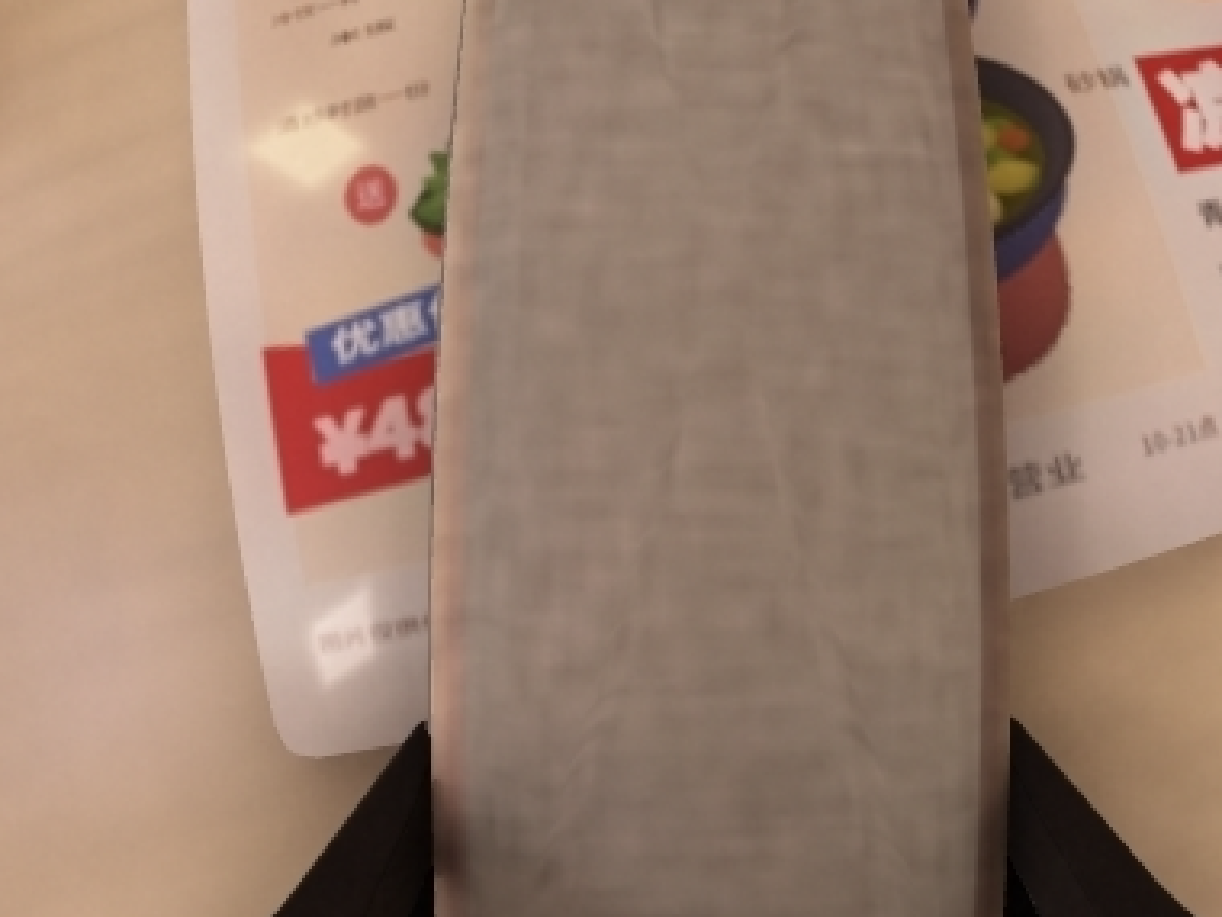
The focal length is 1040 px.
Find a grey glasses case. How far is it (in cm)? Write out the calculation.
Position in the image: (667, 114)
Edge pixels: (434, 381), (1003, 381)
Apparent size = 1003 - 434 = 569 px
True size ≈ 5.7 cm
Distance from the camera = focal length · true size / apparent size = 1040 · 5.7 / 569 = 10.4 cm
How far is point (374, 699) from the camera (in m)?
0.126
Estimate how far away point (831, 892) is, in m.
0.091
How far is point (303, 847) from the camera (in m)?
0.123
